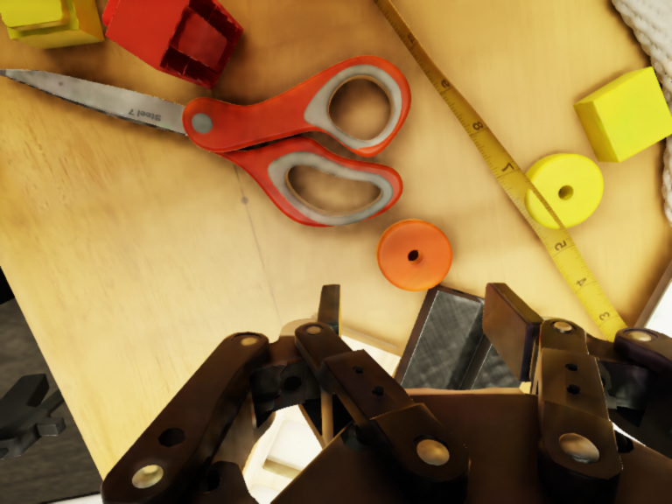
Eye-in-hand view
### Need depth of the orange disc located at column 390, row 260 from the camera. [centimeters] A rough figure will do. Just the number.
21

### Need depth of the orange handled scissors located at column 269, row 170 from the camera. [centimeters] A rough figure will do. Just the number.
20

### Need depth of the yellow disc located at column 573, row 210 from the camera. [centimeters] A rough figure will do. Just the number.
20

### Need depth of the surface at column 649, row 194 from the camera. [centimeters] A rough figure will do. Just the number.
21

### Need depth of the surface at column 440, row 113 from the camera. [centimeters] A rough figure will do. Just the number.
20

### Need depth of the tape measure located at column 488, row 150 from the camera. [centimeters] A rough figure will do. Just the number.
20

